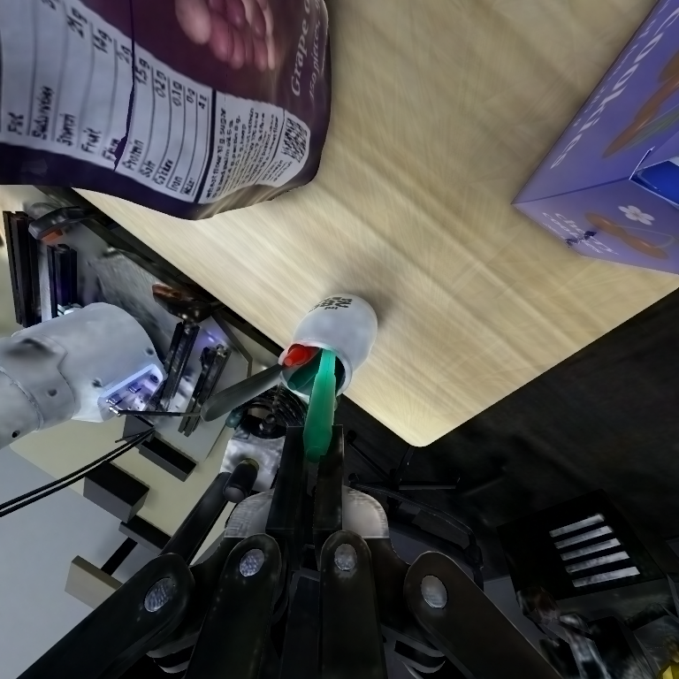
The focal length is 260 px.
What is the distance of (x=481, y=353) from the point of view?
0.805 feet

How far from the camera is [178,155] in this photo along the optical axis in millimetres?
109

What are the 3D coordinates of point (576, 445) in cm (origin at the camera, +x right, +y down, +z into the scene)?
(110.6, 49.4, 119.6)

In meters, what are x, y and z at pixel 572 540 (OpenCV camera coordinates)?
(1.110, 0.958, 1.218)

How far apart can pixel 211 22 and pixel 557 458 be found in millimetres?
1751

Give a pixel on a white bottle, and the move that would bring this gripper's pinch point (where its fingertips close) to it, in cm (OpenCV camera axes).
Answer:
[354,334], offset (2.0, -4.3, 8.8)

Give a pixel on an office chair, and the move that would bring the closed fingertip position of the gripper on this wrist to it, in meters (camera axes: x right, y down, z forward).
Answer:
(416,545), offset (0.286, 0.699, 0.817)

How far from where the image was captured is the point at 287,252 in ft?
0.820

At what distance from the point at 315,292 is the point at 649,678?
1.829 m

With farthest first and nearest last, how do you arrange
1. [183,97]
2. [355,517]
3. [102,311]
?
[102,311] > [183,97] > [355,517]

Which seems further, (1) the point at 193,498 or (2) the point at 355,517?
(1) the point at 193,498

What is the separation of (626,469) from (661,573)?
376mm

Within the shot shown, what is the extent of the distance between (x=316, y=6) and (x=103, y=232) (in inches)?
15.83

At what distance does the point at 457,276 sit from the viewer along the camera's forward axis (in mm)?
221

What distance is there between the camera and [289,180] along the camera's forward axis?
202 millimetres

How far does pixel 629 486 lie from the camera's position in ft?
4.000

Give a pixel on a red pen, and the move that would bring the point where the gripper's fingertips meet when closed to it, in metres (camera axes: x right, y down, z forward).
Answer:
[294, 352], offset (-0.020, -0.032, 0.059)

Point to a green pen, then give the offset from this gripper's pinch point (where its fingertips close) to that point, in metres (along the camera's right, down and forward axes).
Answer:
[317,435], offset (0.001, -0.007, -0.014)

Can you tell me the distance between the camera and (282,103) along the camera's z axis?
15.0 centimetres

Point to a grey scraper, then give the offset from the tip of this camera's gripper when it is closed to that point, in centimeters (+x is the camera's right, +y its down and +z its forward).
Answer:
(240, 397), offset (-5.4, -0.3, 6.0)

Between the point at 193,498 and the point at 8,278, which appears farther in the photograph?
the point at 193,498

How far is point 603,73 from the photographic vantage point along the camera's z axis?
15.3 centimetres
